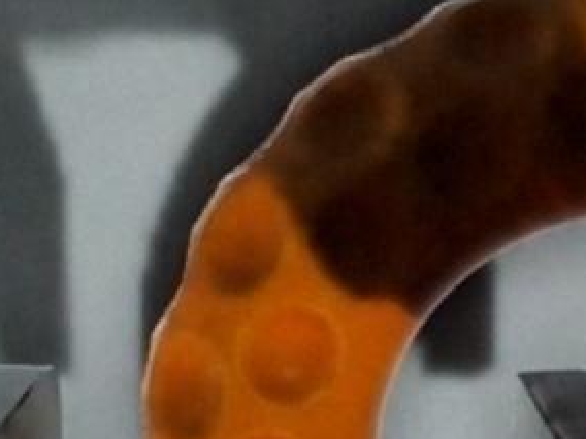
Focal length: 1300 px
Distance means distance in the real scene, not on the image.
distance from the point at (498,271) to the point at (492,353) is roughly 9 millimeters
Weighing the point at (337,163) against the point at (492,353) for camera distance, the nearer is the point at (337,163).
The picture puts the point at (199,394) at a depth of 114 millimeters.
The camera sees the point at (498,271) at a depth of 132 millimeters.
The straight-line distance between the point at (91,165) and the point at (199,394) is 29 millimeters.
